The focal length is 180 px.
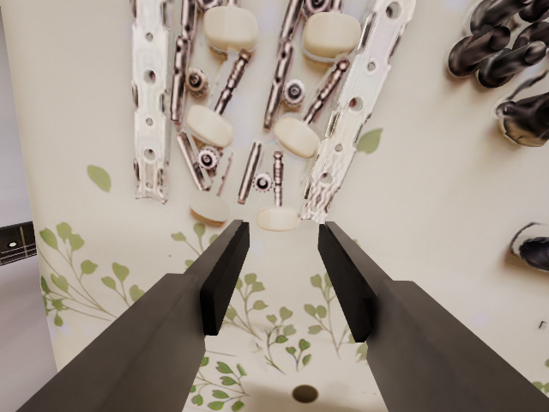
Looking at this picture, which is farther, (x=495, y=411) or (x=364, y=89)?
(x=364, y=89)

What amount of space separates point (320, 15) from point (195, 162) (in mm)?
82

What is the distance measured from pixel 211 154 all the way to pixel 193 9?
0.059m

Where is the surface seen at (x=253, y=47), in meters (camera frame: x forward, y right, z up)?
(0.080, -0.009, 0.070)

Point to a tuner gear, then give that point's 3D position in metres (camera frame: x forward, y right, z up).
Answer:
(298, 97), at (0.081, 0.011, 0.049)

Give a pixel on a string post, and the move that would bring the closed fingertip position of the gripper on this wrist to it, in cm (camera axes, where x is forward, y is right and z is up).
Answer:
[256,148], offset (0.4, -1.3, 4.1)

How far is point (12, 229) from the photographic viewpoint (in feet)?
0.798

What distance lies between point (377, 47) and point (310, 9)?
1.23 inches

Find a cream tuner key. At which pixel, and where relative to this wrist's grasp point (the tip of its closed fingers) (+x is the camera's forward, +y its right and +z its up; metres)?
[274, 222], offset (0.011, -0.004, 0.004)

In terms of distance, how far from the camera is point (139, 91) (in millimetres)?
84

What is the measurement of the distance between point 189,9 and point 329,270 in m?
0.118

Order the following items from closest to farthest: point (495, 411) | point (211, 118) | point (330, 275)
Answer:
point (495, 411) < point (330, 275) < point (211, 118)

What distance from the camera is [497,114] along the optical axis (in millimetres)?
82

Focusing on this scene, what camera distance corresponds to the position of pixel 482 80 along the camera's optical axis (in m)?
0.078

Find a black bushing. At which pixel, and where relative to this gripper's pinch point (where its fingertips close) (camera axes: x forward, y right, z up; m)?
(492, 69), offset (-0.007, 0.087, 0.070)

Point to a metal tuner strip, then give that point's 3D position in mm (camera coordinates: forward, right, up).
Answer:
(383, 45), at (75, 46, 67)

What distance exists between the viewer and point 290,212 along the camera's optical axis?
93mm

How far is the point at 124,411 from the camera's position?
0.020 metres

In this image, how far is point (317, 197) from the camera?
92 mm

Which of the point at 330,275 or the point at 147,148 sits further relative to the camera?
the point at 147,148

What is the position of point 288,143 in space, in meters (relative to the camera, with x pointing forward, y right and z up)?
(0.084, 0.007, 0.029)

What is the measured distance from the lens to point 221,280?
0.044 m
